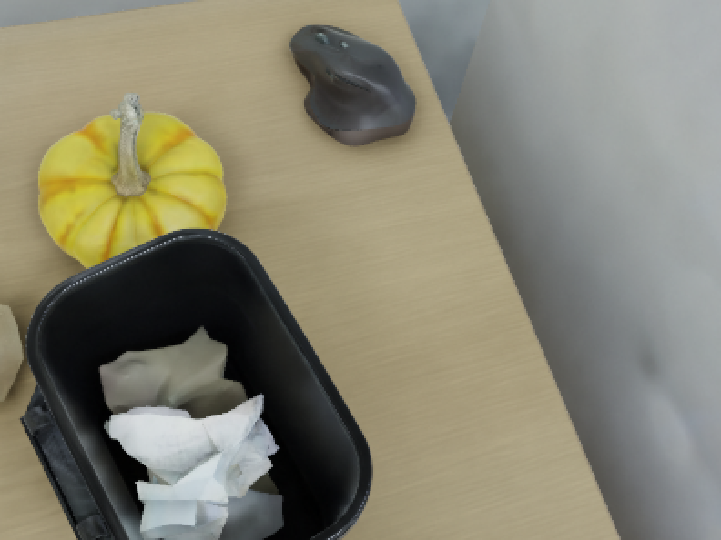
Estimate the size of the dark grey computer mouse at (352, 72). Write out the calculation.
Physical size ≈ 10.2 cm
Endpoints: (341, 29), (370, 143)
Size in the image = √((370 - 341)² + (143 - 29)²) = 118 px
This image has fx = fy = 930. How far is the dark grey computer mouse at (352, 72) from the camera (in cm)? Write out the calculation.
Distance from the camera = focal length · physical size / size in the image = 930 · 10.2 / 118 = 80.4 cm
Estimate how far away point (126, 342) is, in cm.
58.4
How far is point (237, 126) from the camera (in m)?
0.75
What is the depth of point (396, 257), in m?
0.72
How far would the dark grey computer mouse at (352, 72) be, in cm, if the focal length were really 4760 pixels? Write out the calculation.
Distance from the camera = focal length · physical size / size in the image = 4760 · 10.2 / 118 = 411.5 cm
